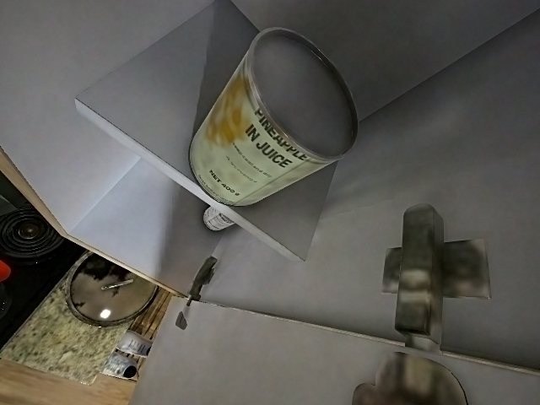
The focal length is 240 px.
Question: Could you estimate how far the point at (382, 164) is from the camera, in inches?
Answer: 9.1

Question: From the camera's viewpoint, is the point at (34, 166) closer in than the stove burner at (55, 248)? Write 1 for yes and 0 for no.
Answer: 1

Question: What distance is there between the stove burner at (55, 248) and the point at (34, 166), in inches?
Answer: 33.7

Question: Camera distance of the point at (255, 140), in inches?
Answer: 4.9

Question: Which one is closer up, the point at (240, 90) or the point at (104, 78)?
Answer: point at (240, 90)

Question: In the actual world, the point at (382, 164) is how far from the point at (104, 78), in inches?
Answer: 9.5

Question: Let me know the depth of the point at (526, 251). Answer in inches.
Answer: 4.3

